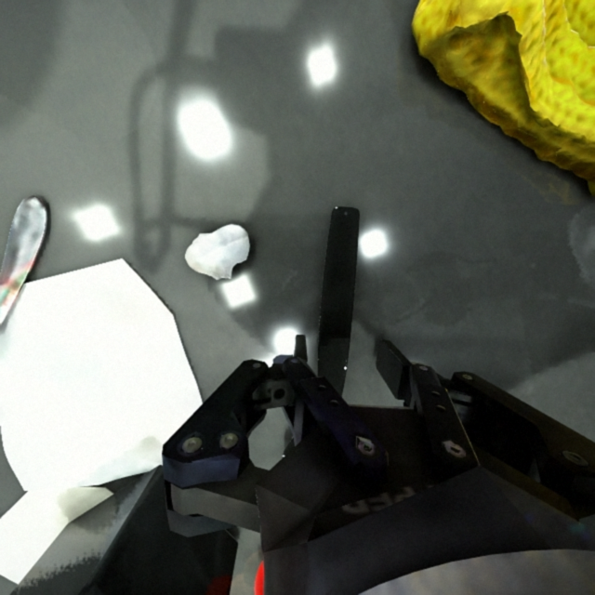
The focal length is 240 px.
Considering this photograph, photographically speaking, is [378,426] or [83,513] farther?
[83,513]

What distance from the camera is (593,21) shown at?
12.3 cm

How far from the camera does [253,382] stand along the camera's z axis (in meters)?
0.101

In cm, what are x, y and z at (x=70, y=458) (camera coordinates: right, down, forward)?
(-17.6, 12.5, 18.3)

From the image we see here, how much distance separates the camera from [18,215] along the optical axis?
146 mm

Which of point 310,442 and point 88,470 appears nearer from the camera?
point 310,442

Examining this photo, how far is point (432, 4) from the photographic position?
11.7cm

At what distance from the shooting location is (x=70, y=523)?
0.621 ft

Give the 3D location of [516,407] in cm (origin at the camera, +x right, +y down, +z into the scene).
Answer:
(8.6, 4.3, 9.3)

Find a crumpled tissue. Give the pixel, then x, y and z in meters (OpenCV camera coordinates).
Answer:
[209,247], at (-0.054, -0.030, 0.144)

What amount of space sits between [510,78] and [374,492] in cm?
20.2

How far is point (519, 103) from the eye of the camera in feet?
0.433

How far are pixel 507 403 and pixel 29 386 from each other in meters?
0.288

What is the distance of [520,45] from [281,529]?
0.210m

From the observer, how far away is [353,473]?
62mm

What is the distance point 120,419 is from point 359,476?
194 mm

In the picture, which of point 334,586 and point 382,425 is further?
point 382,425

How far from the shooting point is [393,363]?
0.139 meters
